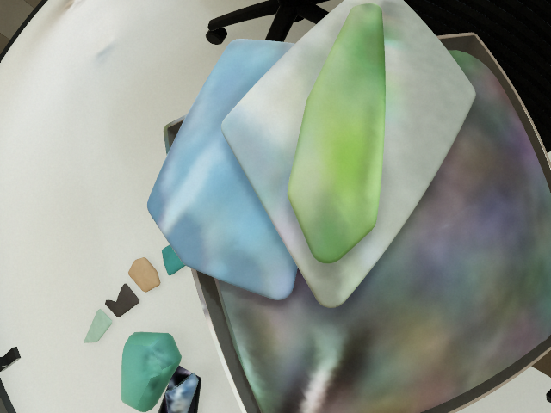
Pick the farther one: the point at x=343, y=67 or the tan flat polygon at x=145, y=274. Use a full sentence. Of the point at x=343, y=67 and the tan flat polygon at x=145, y=274, the one with the larger depth is the tan flat polygon at x=145, y=274.
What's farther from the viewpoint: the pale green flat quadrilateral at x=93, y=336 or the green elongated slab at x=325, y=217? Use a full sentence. Comparing the green elongated slab at x=325, y=217 and the pale green flat quadrilateral at x=93, y=336, the more distant object is the pale green flat quadrilateral.
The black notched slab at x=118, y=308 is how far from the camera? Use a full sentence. The camera sees the black notched slab at x=118, y=308 at a depth of 0.599 meters.
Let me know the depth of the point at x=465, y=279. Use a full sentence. The camera sees the point at x=465, y=279 at a depth of 0.124 meters.
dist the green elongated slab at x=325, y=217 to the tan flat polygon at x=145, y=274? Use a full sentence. The segment joining the green elongated slab at x=325, y=217 and the tan flat polygon at x=145, y=274 has a length of 0.610 meters.
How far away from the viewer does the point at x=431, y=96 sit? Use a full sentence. From the viewpoint of this photo, the point at x=431, y=96 is 0.133 meters away.
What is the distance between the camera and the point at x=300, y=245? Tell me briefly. The point at x=300, y=245 is at a depth of 0.130 meters.
